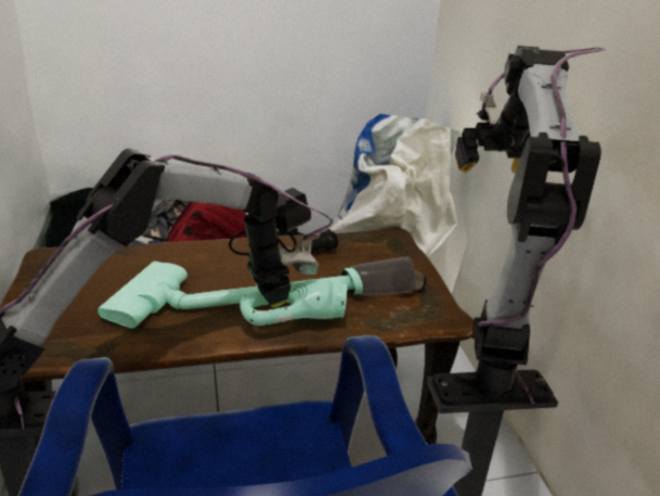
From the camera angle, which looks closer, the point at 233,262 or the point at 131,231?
the point at 131,231

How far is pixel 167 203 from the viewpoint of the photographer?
69.46 inches

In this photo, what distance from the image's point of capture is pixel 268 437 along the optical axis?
91.8 cm

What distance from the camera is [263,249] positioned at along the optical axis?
1.083 meters

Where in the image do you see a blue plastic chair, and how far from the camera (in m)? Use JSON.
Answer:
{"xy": [264, 458], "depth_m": 0.888}

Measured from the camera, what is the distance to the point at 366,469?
33.1cm

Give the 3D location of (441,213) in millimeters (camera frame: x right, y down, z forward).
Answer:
(308, -96, 1585)

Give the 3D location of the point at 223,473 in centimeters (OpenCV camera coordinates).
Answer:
(-15.9, 33.9, 86.2)

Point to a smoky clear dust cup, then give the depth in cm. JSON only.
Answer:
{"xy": [395, 280], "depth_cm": 125.6}

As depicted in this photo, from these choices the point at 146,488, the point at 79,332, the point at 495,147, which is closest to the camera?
the point at 146,488

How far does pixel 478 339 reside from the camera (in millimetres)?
960

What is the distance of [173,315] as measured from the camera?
3.894 ft

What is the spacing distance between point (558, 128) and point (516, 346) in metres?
0.372

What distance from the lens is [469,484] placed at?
109.1cm

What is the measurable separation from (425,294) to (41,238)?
1.056 meters

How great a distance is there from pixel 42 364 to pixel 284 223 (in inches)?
19.89

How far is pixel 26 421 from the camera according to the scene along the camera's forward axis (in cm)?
87.2

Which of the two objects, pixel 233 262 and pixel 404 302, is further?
pixel 233 262

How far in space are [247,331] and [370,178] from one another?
25.53 inches
